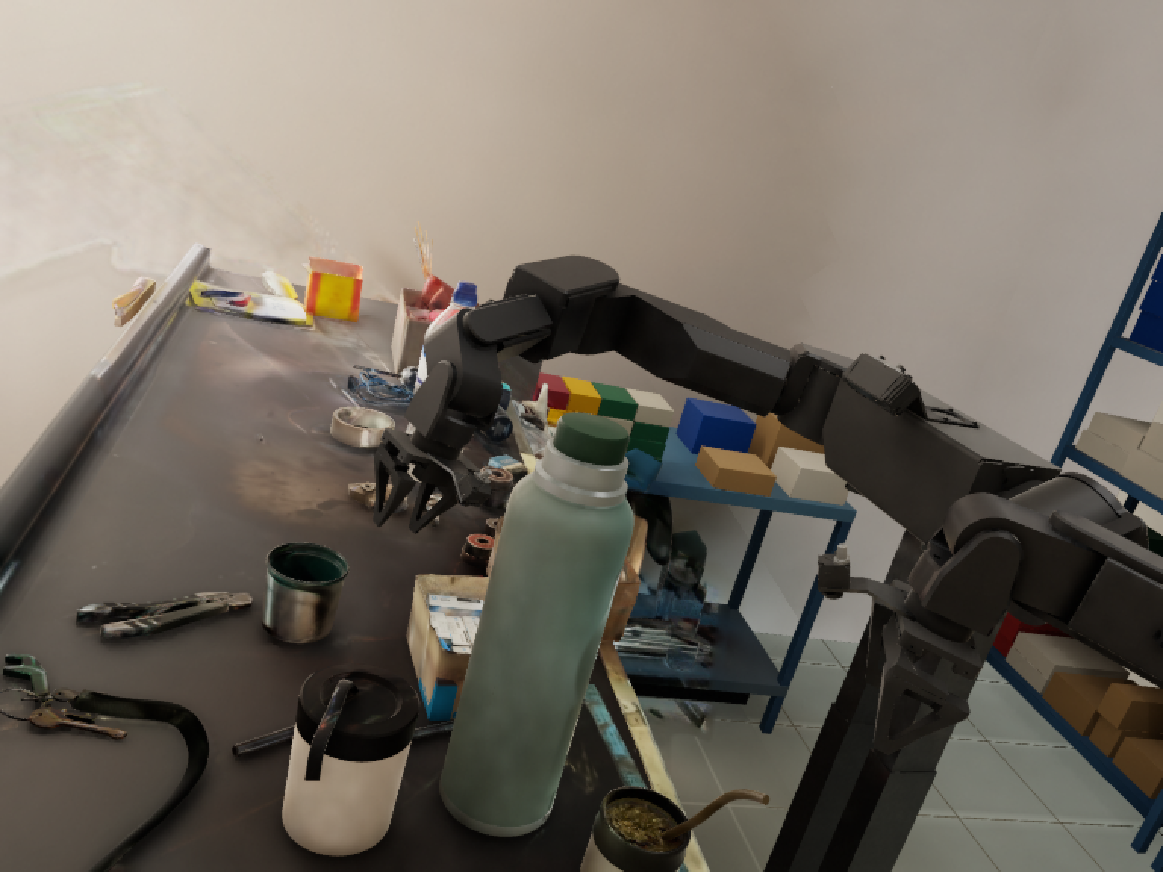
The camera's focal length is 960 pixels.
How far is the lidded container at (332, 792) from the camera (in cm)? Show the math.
True size ≈ 7.7 cm
Edge pixels: (286, 786), (394, 802)
Size in pixels = √((394 - 286)² + (802 - 786)²) = 109 px
Depth = focal length × true size / size in pixels = 960 × 7.7 / 109 = 67.8 cm
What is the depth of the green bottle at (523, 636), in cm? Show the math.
True size ≈ 9.0 cm
Edge pixels: (478, 625), (596, 656)
Size in pixels = √((596 - 478)² + (656 - 625)²) = 122 px
Depth = focal length × true size / size in pixels = 960 × 9.0 / 122 = 70.8 cm
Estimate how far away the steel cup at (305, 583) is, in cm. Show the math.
True size ≈ 9.7 cm
Edge pixels: (301, 643), (309, 543)
Size in pixels = √((309 - 301)² + (643 - 543)²) = 100 px
Depth = focal length × true size / size in pixels = 960 × 9.7 / 100 = 93.1 cm
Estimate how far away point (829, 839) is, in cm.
137.3
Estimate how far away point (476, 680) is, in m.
0.709
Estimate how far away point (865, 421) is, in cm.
113.9
